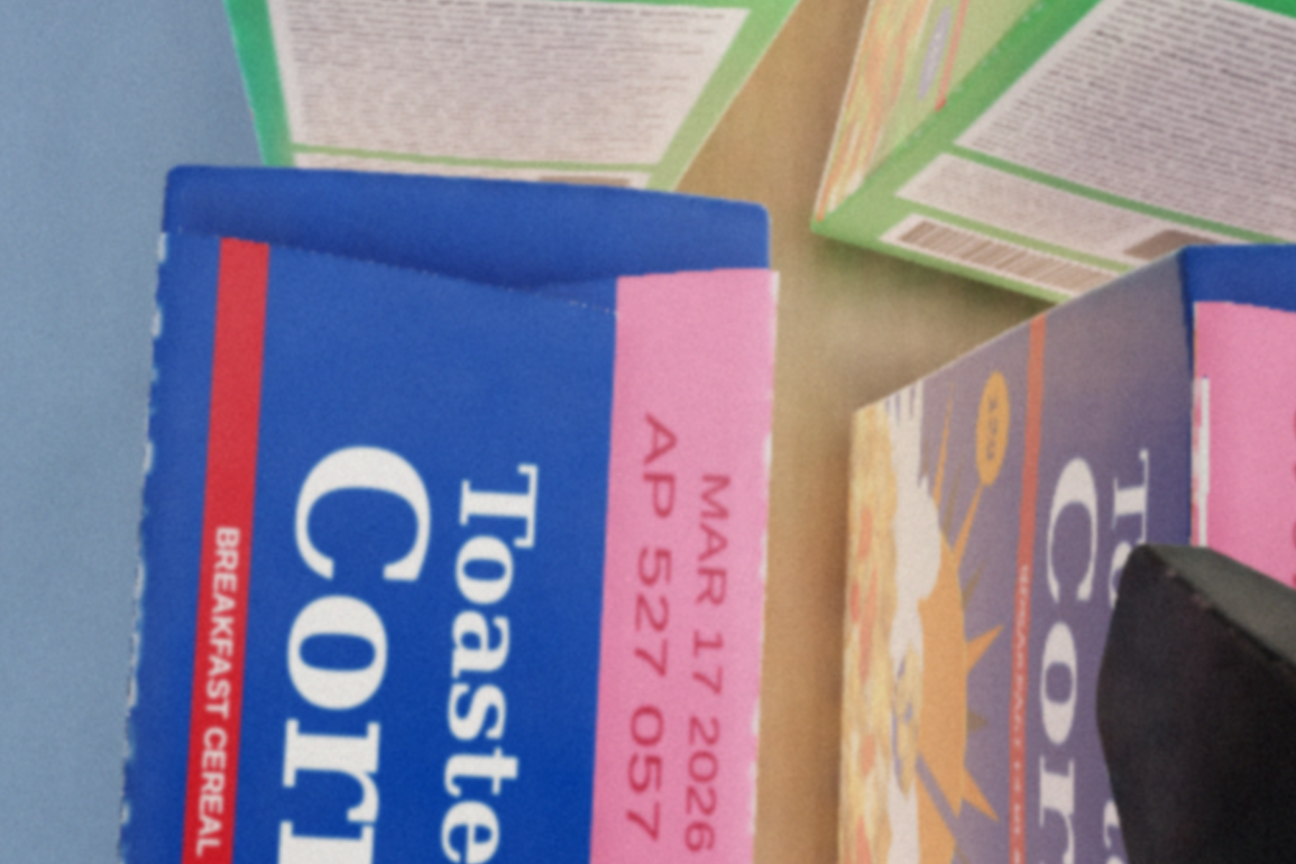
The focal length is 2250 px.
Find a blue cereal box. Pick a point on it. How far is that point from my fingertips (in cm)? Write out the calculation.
Where the fingertips would meet: pixel (497, 611), depth ~ 11.3 cm
Blue cereal box: pixel (435, 461), depth ~ 15.6 cm
Forward = object depth - fingertip depth = 15.6 - 11.3 = 4.3 cm
Right of the fingertips ~ -0.3 cm
Down from the fingertips ~ -0.8 cm
Distance = sqrt(forward**2 + right**2 + down**2) = sqrt(4.3**2 + (-0.3)**2 + (-0.8)**2) = 4.4 cm
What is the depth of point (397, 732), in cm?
15.5
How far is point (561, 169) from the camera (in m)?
0.228
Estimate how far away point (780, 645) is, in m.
0.276
